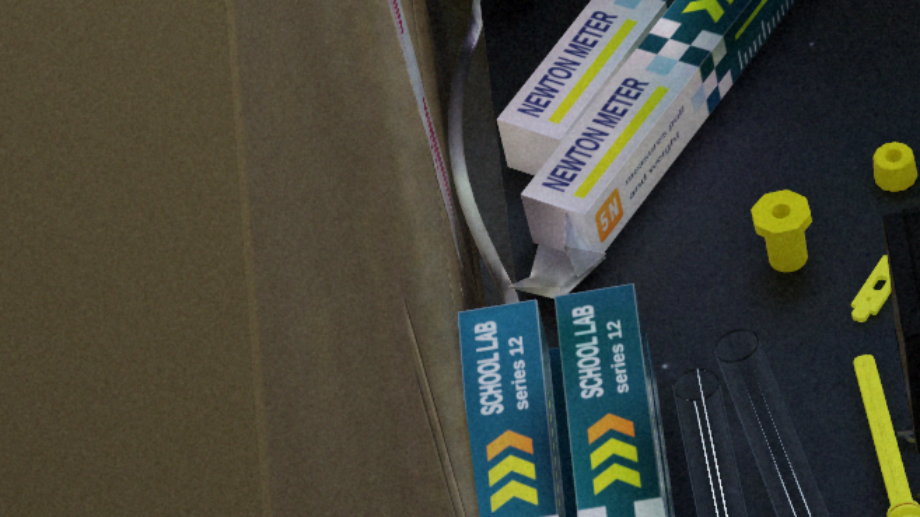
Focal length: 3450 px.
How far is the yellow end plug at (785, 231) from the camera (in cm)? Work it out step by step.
Real size: about 3.4 cm
Edges: (774, 192), (797, 270)
Apparent size = sqrt((797 - 774)^2 + (270 - 192)^2) = 81 px
Depth = focal length * real size / apparent size = 3450 * 3.4 / 81 = 144.8 cm
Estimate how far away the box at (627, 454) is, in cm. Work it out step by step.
Real size: about 3.3 cm
Edges: (571, 462), (659, 450)
Apparent size = sqrt((659 - 571)^2 + (462 - 450)^2) = 89 px
Depth = focal length * real size / apparent size = 3450 * 3.3 / 89 = 127.9 cm
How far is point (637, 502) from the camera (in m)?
1.266
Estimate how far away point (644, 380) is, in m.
1.308
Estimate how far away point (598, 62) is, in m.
1.479
